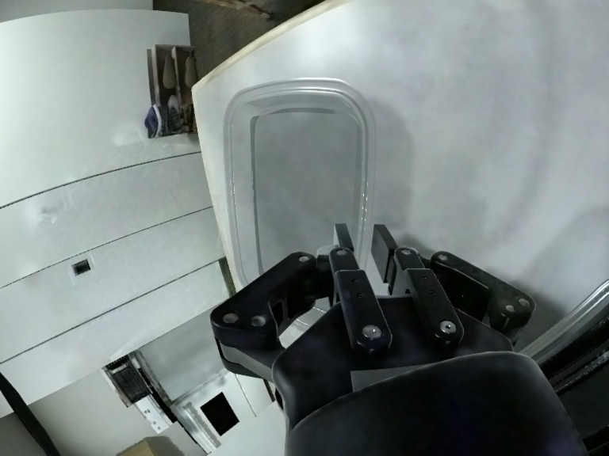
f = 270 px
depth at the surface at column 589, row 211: 88 millimetres
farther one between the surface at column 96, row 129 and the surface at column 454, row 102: The surface at column 96, row 129
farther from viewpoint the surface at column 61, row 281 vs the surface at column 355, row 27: The surface at column 61, row 281
